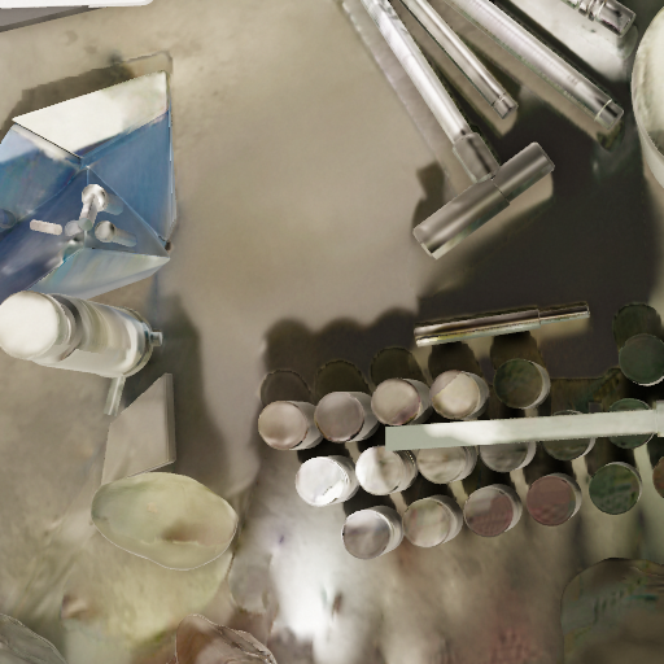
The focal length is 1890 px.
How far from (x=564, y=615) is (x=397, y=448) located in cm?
20.8

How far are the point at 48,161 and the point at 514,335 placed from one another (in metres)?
0.427

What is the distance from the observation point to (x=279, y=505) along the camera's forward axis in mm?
1666

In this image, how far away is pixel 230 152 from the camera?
1.688 m

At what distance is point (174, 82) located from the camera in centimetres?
170.1

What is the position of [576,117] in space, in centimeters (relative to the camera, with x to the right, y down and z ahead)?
(21.1, -18.5, 163.1)

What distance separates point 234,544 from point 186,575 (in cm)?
5.2

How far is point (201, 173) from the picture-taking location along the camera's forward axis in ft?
5.553

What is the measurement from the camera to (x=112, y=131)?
1617 millimetres

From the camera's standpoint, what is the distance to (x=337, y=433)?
157.2 centimetres

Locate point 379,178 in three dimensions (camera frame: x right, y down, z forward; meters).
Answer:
(0.042, -0.135, 1.662)

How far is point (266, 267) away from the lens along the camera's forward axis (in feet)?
5.503

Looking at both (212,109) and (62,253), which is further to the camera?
(212,109)

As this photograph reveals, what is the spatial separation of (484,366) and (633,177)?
207mm

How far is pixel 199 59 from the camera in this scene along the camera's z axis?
1.697 metres
